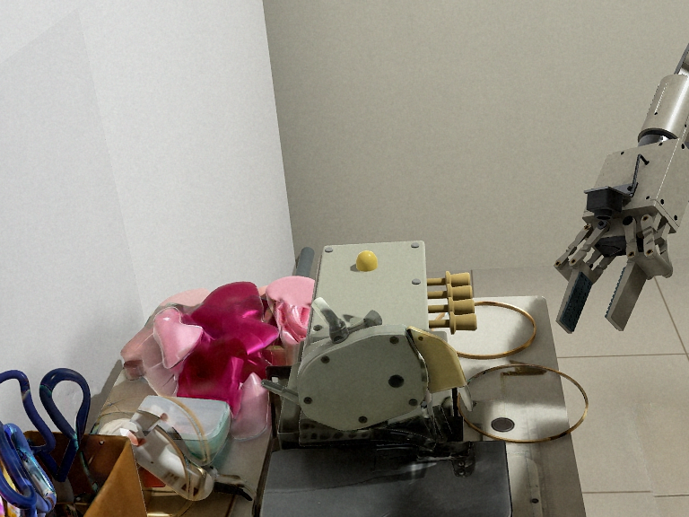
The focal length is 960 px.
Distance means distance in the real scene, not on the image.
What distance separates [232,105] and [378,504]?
1.567 meters

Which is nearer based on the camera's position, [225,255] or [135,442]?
[135,442]

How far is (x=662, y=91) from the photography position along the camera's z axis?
0.933 metres

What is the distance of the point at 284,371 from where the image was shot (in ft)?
3.204

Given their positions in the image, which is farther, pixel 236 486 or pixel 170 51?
pixel 170 51

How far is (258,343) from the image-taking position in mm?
1159

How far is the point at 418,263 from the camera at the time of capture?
0.982 m

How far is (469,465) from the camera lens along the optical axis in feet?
2.848

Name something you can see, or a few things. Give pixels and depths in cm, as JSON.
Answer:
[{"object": "navy scissors", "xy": [46, 384], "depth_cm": 88.3}, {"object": "overlock sewing machine", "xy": [314, 402], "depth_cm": 84.5}, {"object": "blue handled scissors", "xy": [44, 495], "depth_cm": 87.1}]

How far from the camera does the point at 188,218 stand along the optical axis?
72.43 inches

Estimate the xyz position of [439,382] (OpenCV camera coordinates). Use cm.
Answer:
(8.3, 10.8, 83.7)

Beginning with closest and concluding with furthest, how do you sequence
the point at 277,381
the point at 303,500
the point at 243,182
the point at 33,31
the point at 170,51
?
1. the point at 303,500
2. the point at 277,381
3. the point at 33,31
4. the point at 170,51
5. the point at 243,182

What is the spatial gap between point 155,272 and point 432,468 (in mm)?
864

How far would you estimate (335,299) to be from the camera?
0.932 meters

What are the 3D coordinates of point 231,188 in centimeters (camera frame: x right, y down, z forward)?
(-26.0, -15.9, 220.7)

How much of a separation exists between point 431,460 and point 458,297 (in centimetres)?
18.2

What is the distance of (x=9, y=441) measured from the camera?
0.848 m

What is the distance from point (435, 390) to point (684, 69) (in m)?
0.411
